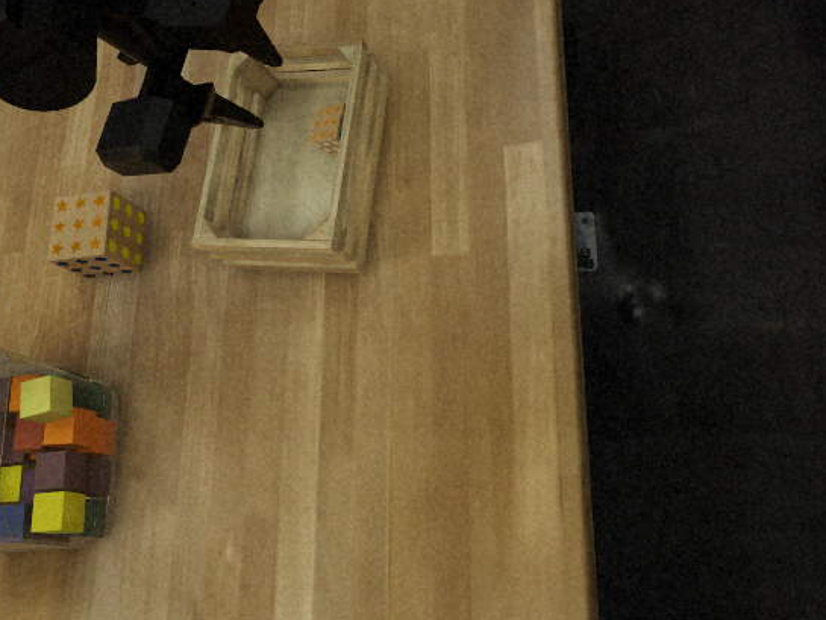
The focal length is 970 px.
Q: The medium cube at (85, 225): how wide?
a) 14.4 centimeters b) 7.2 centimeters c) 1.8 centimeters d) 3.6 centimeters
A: b
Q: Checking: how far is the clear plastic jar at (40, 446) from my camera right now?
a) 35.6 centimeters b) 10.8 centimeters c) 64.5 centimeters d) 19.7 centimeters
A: c
